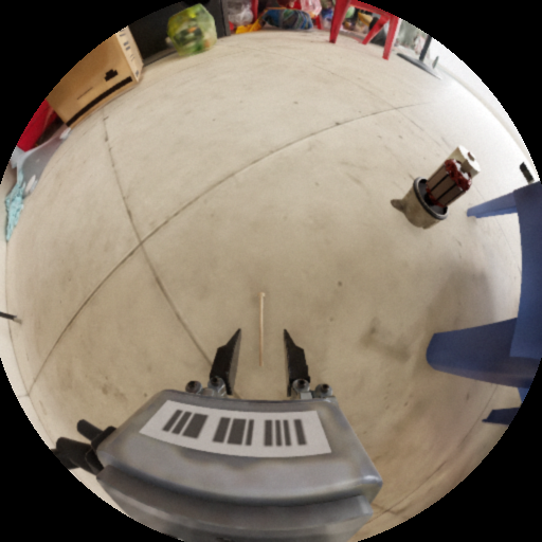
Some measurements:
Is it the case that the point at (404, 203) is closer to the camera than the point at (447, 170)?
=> No.
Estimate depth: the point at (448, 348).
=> 137 mm.
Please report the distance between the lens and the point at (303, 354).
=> 122 mm.
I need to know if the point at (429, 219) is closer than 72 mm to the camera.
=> No.
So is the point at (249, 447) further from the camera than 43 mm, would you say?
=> No.
